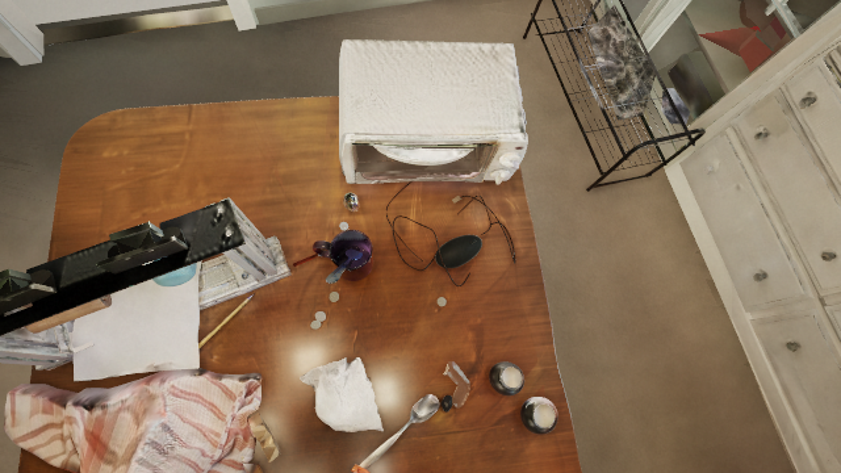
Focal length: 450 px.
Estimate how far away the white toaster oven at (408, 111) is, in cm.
84.9
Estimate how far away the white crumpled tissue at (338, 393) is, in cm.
81.9
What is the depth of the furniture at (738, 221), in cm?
161.0
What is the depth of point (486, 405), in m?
0.888
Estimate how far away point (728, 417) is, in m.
1.701
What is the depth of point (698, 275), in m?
1.870
